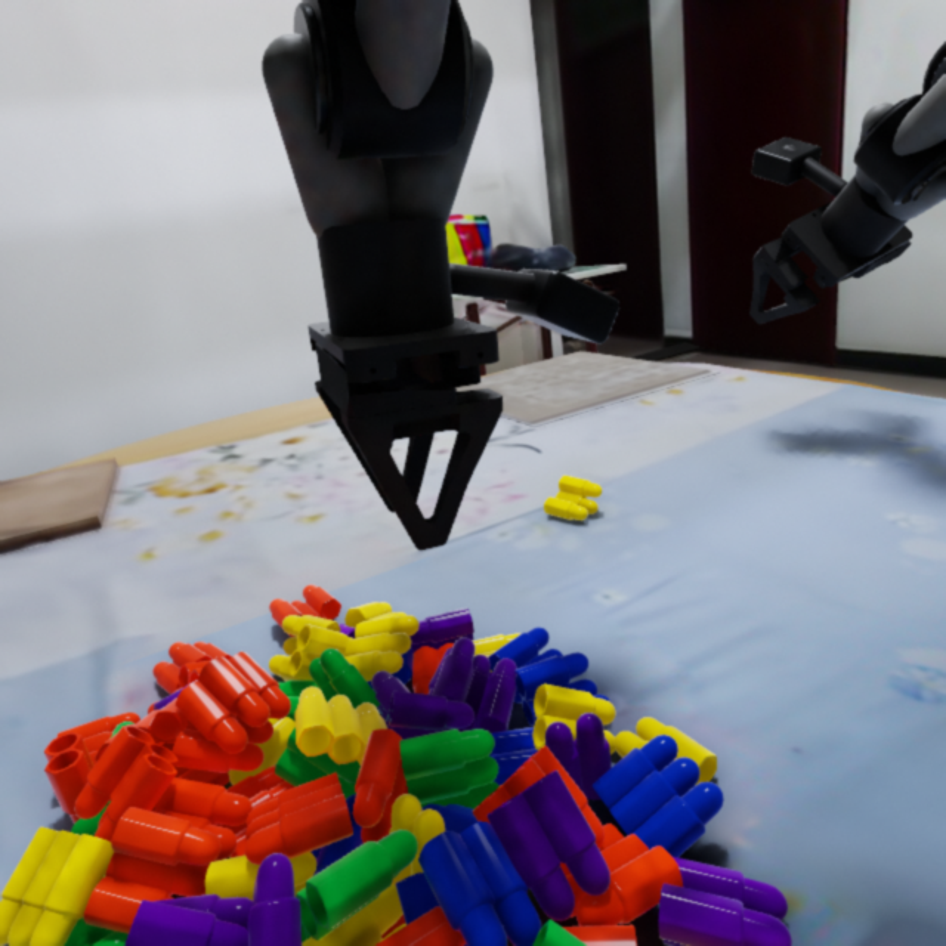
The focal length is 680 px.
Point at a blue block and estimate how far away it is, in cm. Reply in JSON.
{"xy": [487, 911], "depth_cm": 20.7}
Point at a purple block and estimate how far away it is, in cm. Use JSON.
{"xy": [534, 825], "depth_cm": 22.7}
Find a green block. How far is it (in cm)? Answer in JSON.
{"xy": [371, 866], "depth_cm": 22.1}
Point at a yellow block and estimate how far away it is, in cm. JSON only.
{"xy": [312, 719], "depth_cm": 28.9}
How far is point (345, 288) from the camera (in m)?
0.285
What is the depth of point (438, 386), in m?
0.290
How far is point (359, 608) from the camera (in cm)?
41.4
